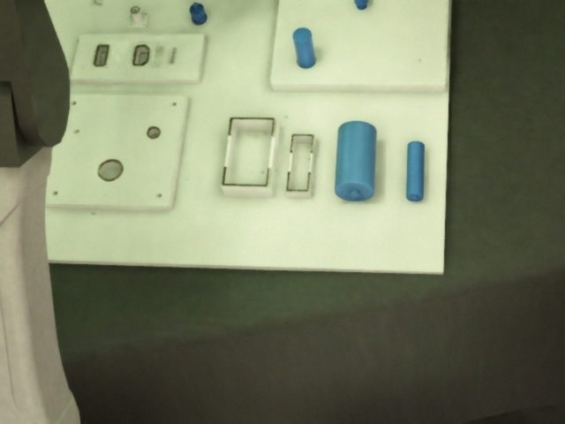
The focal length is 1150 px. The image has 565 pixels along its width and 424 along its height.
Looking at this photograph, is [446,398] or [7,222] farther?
[446,398]

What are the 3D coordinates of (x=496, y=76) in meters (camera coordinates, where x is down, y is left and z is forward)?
(-0.116, -0.183, 0.981)

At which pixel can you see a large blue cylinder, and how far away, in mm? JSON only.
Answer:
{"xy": [352, 188], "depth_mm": 915}

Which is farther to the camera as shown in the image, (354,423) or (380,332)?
(354,423)

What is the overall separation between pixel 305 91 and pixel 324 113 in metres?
0.028

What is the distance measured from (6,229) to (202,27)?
1.421 ft

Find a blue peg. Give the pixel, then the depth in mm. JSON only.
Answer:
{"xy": [301, 40], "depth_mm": 955}

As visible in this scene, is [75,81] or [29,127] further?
[75,81]

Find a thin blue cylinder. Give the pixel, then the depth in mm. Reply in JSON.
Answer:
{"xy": [417, 179], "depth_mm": 920}

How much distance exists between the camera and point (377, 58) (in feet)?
3.217

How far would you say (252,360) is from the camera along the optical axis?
0.941 m

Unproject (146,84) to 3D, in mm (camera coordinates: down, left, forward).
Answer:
(-113, 121, 1014)

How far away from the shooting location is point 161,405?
3.249 feet

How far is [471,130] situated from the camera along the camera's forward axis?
3.147 feet

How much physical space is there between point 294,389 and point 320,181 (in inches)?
7.54

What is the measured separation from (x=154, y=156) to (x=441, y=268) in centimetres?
26.0

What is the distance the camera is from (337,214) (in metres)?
0.930

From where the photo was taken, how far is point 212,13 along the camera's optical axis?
1043mm

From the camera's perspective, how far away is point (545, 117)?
3.137 ft

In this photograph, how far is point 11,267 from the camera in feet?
2.162
